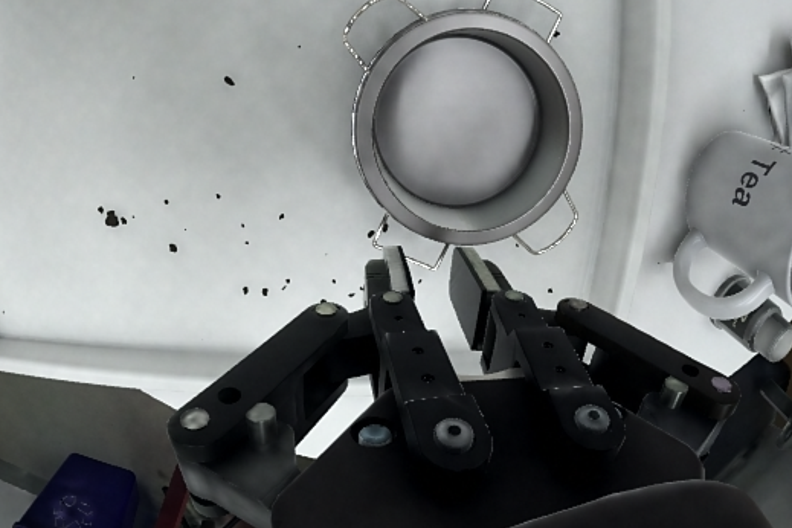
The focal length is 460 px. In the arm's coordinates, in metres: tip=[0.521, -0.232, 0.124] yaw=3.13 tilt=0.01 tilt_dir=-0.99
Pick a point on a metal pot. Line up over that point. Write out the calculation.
Metal pot: pixel (479, 104)
Going straight down, the gripper lands at: (403, 212)
Offset right in the picture ≈ 0.032 m
Offset up in the picture ≈ 0.057 m
Picture right, in the arm's axes = (cos(yaw), sin(yaw)) = (cos(3.13), sin(3.13)) = (-1.000, 0.012)
Picture up, in the arm's axes = (-sin(yaw), cos(yaw)) = (-0.012, -1.000)
Move = offset right · picture right + offset up · picture up = 0.032 · (-1.000, 0.012) + 0.057 · (-0.012, -1.000) = (-0.033, -0.057) m
Goal = tip + move = (0.521, -0.232) + (-0.033, -0.057) = (0.488, -0.289) m
Distance to move = √((-0.033)² + (-0.057)²) = 0.066 m
Already lined up (within 0.02 m)? 0.066 ≥ 0.02, so no
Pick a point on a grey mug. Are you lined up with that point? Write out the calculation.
Grey mug: pixel (737, 179)
Going straight down, the gripper lands at: (403, 212)
Offset right in the picture ≈ 0.188 m
Offset up in the picture ≈ 0.034 m
Picture right, in the arm's axes = (cos(yaw), sin(yaw)) = (cos(3.13), sin(3.13)) = (-1.000, 0.012)
Picture up, in the arm's axes = (-sin(yaw), cos(yaw)) = (-0.012, -1.000)
Move = offset right · picture right + offset up · picture up = 0.188 · (-1.000, 0.012) + 0.034 · (-0.012, -1.000) = (-0.188, -0.032) m
Goal = tip + move = (0.521, -0.232) + (-0.188, -0.032) = (0.333, -0.264) m
Distance to move = √((-0.188)² + (-0.032)²) = 0.191 m
Lined up (within 0.02 m)? 0.191 ≥ 0.02, so no
